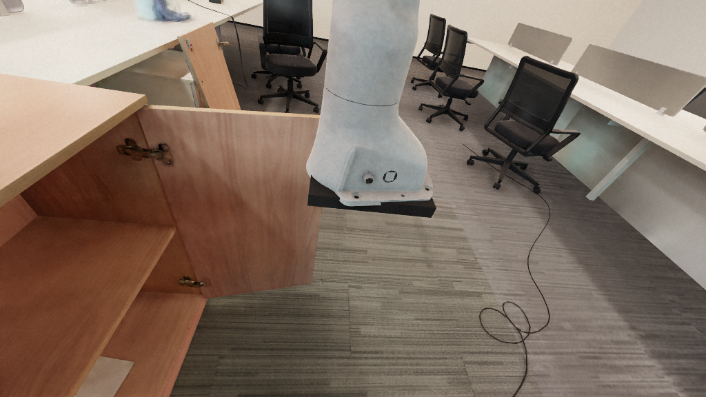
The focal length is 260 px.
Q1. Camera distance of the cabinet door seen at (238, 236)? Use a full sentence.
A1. The cabinet door seen at (238, 236) has a depth from the camera of 0.90 metres.

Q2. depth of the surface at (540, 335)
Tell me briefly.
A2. The surface at (540, 335) is at a depth of 1.29 metres.

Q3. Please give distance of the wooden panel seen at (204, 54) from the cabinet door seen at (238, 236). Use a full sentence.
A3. Measured in 3D, the distance from the wooden panel seen at (204, 54) to the cabinet door seen at (238, 236) is 1.15 metres.

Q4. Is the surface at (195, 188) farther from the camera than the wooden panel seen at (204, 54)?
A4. no

